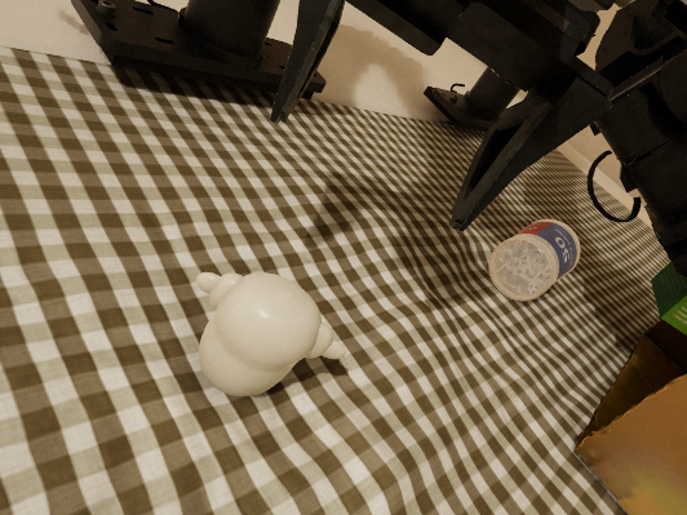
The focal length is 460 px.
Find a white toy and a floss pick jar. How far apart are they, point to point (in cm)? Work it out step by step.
White toy: pixel (235, 343), depth ≈ 19.5 cm
Floss pick jar: pixel (515, 278), depth ≈ 42.0 cm
Difference in the image plane ≈ 18.2 cm
Depth difference = 42.0 - 19.5 = 22.5 cm
Total distance = √(difference in the image plane² + depth difference²) = √(18.2² + 22.5²) = 28.9 cm
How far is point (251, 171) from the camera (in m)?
0.34
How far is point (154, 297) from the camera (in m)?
0.23
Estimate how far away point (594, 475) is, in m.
0.32
